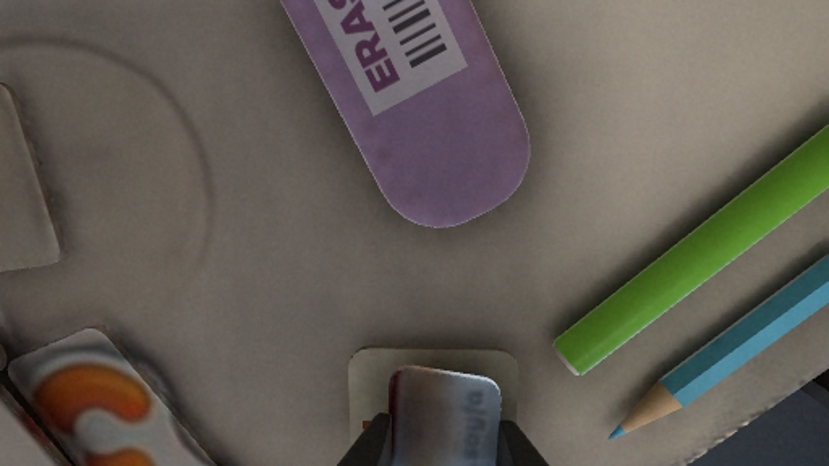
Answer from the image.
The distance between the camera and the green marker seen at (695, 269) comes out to nine centimetres.
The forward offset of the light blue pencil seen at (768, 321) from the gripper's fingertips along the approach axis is one centimetre.
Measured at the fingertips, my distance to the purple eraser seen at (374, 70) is eight centimetres.
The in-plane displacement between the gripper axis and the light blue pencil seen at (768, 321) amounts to seven centimetres right and three centimetres up.
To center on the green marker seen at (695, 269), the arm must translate right.
